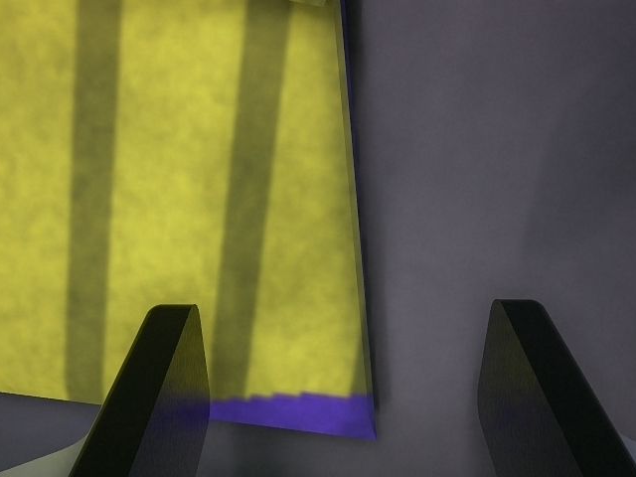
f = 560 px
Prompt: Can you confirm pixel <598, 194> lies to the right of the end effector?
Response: Yes

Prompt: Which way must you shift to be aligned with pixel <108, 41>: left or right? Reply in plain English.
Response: To reach pixel <108, 41>, the hand has to go left.

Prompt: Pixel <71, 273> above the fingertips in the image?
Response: Yes.

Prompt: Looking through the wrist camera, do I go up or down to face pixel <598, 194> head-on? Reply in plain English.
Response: In this camera frame, the fingers aim at pixel <598, 194> once they move up.

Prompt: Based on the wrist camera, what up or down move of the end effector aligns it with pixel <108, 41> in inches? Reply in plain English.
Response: In the end effector frame, the vertical misalignment between the approach axis and pixel <108, 41> is 1.6 inches up.

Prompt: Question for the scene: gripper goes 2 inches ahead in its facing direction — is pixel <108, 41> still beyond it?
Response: No

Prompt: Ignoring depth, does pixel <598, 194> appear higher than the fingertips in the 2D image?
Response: Yes.

